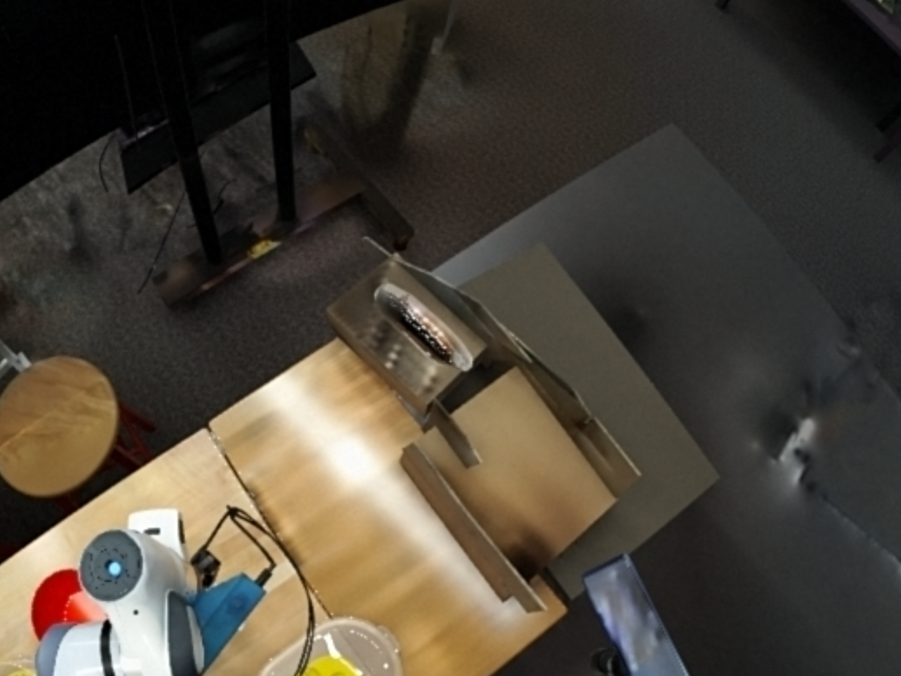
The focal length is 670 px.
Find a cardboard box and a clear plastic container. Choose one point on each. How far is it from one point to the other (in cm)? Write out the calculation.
Cardboard box: at (501, 483), depth ≈ 103.2 cm
Clear plastic container: at (408, 326), depth ≈ 98.7 cm
Difference across the image ≈ 27.3 cm
Depth difference = 103.2 - 98.7 = 4.5 cm
Straight-line distance = √(difference across the image² + depth difference²) = √(27.3² + 4.5²) = 27.7 cm
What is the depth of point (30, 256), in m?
1.892
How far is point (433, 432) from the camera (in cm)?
102.6
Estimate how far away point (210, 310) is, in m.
2.008
